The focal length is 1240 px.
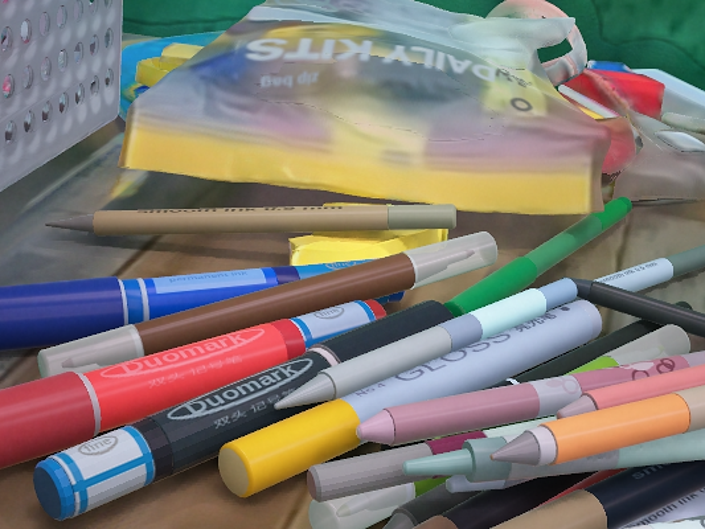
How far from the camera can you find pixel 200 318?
37.2 cm

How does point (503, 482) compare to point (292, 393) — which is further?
point (292, 393)

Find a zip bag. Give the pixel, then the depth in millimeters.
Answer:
(466, 111), 489 millimeters

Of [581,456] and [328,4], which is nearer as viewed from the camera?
[581,456]

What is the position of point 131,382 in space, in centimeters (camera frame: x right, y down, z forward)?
(-6.0, 3.2, 33.7)

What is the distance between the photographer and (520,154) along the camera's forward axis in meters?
0.479

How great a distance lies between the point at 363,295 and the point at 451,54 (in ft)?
0.485

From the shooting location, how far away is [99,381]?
33.4 cm

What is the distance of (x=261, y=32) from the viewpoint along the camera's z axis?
20.28 inches

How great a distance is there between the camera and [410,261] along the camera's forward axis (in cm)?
40.3

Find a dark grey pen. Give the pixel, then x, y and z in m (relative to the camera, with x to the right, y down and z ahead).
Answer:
(632, 300), at (0.090, 0.012, 0.401)

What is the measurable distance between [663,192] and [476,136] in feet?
0.301

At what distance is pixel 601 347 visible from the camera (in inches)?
15.23

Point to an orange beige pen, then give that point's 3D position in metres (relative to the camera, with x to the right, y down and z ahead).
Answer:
(691, 409), at (0.079, 0.034, 0.290)

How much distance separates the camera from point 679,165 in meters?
0.535

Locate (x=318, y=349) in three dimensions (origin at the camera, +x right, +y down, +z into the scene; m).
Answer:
(-0.010, 0.024, 0.353)

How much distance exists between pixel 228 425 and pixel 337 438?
2.9cm

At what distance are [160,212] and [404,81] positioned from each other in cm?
11.3

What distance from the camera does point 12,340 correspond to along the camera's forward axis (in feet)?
1.222

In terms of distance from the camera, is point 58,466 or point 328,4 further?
point 328,4
